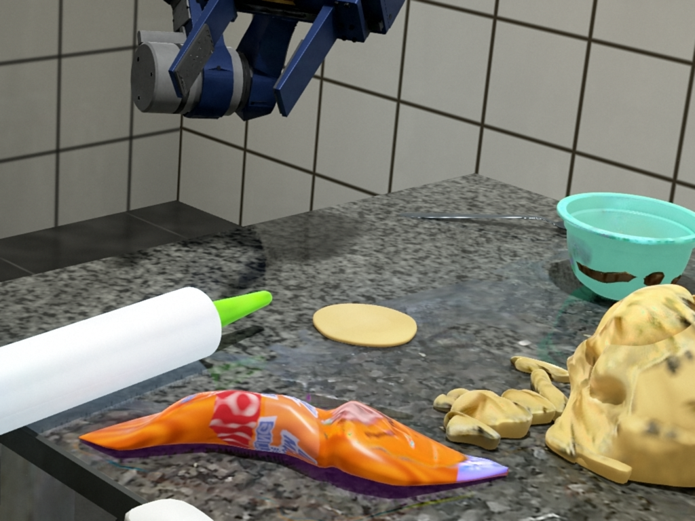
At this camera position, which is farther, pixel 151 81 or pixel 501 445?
pixel 151 81

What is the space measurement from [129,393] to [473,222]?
18.84 inches

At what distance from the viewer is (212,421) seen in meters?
0.86

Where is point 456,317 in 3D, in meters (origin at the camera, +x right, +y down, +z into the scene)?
(0.081, 0.042, 1.104)

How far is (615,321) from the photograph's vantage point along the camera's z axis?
3.002 ft

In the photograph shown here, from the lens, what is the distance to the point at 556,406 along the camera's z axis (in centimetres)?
94.8

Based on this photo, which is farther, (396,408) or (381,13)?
(381,13)

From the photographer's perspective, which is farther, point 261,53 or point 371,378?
point 261,53

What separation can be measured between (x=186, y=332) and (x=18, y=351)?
0.12 m

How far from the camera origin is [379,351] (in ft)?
3.38

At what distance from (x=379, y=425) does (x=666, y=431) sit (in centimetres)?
16.7

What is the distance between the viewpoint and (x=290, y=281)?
45.02 inches

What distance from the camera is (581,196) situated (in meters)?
1.21

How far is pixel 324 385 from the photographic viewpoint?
0.97m

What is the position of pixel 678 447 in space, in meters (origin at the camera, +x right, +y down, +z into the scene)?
(0.192, 0.108, 0.865)

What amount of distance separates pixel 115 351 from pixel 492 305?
0.34 m

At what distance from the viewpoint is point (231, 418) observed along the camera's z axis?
0.86 meters
